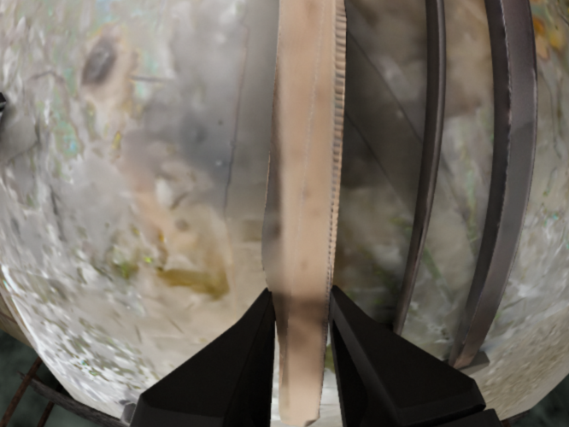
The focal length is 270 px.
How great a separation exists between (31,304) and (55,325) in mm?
42

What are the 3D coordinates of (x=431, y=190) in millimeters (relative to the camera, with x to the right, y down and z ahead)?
(72, -12, 120)

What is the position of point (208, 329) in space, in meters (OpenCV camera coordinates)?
(-0.064, 0.096, 0.209)

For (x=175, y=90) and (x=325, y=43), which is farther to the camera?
(x=175, y=90)

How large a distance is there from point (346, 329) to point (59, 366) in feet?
1.63

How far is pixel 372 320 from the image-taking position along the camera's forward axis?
0.240ft

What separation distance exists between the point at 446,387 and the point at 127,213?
19.0 cm

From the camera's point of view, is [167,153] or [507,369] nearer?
[167,153]

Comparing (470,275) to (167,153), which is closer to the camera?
(167,153)

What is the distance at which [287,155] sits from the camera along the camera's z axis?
81 millimetres

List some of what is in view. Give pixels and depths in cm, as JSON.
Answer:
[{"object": "light wooden strip", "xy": [309, 259], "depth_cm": 9.9}]

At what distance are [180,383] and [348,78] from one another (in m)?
0.14

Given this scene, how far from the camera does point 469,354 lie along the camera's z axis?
19.9cm

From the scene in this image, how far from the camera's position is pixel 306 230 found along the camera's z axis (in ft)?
0.30

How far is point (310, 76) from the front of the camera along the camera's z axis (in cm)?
7.1

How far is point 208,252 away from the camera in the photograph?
175 millimetres

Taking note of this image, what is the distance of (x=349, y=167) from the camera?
14.8 centimetres

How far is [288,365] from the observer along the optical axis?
0.13m
